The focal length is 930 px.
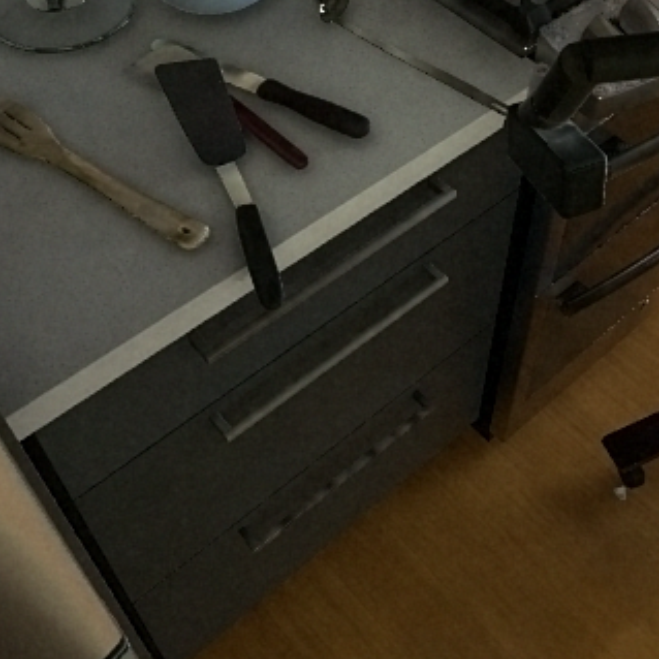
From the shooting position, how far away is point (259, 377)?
1.076 meters

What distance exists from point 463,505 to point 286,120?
3.070 ft

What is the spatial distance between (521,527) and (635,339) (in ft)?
1.589

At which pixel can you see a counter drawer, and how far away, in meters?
(457, 273), 1.253 meters

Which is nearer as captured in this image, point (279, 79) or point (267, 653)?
point (279, 79)

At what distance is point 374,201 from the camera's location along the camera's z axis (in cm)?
96.0

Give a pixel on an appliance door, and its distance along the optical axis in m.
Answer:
(655, 250), 1.441 m

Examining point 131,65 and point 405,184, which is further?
point 131,65

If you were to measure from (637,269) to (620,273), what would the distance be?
31 mm

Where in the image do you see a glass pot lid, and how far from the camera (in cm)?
(100, 7), 108.6 cm

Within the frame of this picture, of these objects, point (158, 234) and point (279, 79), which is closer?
point (158, 234)

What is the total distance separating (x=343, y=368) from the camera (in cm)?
120.8

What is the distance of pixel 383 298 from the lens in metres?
1.154

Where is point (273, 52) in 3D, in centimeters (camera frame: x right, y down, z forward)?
(-6.4, -31.9, 106.1)

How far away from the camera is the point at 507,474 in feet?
5.687

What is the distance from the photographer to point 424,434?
1.579m

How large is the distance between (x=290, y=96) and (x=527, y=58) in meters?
0.282

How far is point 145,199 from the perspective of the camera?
36.55 inches

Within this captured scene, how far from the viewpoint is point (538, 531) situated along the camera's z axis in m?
1.669

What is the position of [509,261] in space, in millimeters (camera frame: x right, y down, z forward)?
(265, -101, 1353)
